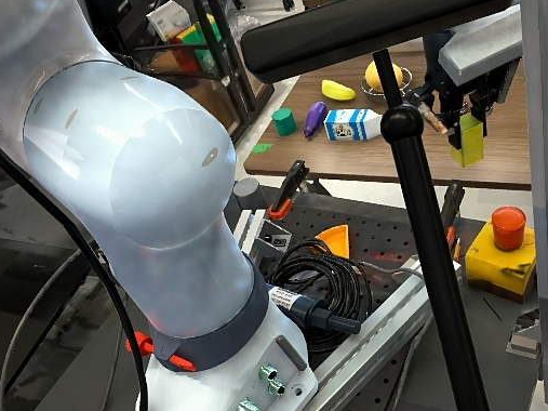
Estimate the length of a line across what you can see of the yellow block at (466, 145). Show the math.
Real size ≈ 6.7 cm
Edge pixels: (466, 113), (467, 166)
Size in the image = √((467 − 466)² + (166 − 113)²) = 53 px
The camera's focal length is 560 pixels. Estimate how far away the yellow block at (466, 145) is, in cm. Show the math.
Distance = focal length × real size ÷ size in the image = 560 × 6.7 ÷ 53 = 70.8 cm
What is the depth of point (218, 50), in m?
2.105
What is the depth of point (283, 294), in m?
0.683
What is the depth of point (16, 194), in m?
1.621
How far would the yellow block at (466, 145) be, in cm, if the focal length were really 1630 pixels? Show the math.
Distance = focal length × real size ÷ size in the image = 1630 × 6.7 ÷ 53 = 206.1 cm
